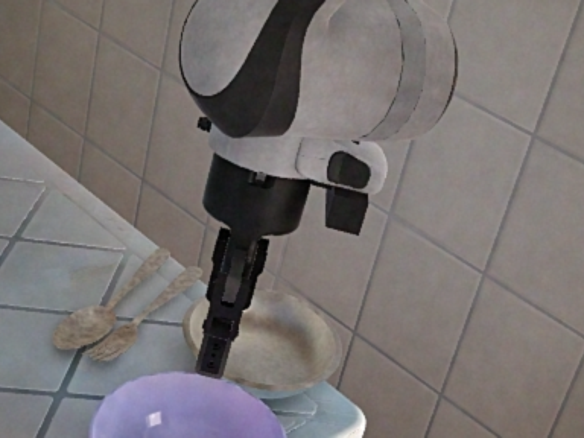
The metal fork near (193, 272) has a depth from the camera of 1.09 m.
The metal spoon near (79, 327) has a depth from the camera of 0.98 m.
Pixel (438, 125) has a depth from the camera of 1.74 m.
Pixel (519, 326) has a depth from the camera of 1.72 m.
